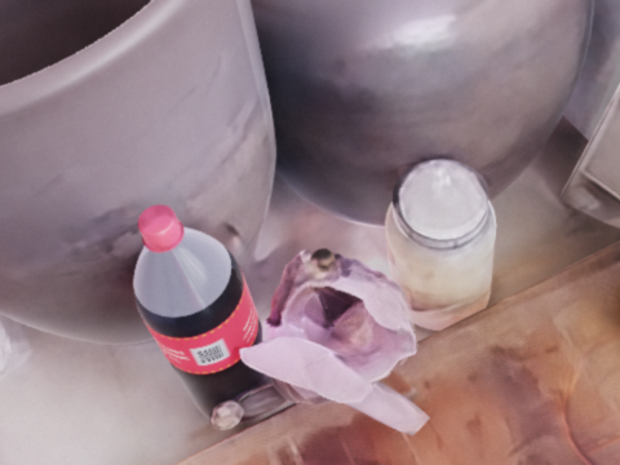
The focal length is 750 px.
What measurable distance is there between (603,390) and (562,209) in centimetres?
28.3

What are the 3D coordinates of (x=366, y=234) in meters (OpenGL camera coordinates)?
(0.075, -0.003, -1.006)

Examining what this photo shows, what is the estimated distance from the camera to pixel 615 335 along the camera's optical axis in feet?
2.67

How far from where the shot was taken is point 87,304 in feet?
2.48

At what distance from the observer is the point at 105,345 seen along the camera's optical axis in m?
0.96

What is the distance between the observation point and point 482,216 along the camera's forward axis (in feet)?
2.53

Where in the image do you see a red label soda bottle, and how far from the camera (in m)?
(211, 326), 0.684 m

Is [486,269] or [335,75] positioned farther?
[486,269]

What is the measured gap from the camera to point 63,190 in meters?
0.62

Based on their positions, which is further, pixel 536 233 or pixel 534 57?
pixel 536 233

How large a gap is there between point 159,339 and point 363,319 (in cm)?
22.3

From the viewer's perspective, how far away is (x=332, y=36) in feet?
2.36

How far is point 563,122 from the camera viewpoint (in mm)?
1074

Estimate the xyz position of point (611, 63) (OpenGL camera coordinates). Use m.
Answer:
(0.369, 0.206, -0.929)

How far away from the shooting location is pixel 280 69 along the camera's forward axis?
77.8cm

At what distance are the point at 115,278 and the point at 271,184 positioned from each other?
23.1 centimetres

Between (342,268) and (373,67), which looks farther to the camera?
(342,268)

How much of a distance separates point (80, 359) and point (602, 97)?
0.75 m
